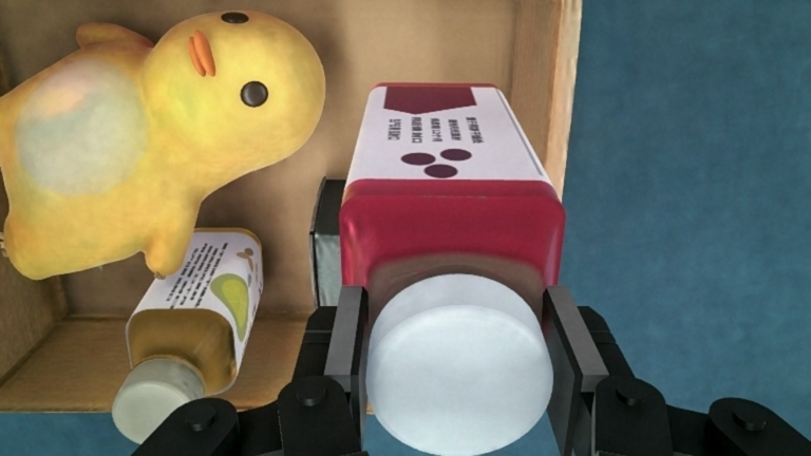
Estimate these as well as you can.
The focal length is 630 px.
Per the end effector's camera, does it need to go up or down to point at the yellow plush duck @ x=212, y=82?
up
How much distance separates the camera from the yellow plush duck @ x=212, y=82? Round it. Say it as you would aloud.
thirty-two centimetres
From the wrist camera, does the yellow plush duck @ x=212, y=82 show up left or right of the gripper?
left
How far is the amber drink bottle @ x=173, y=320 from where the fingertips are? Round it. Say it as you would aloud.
twenty-four centimetres
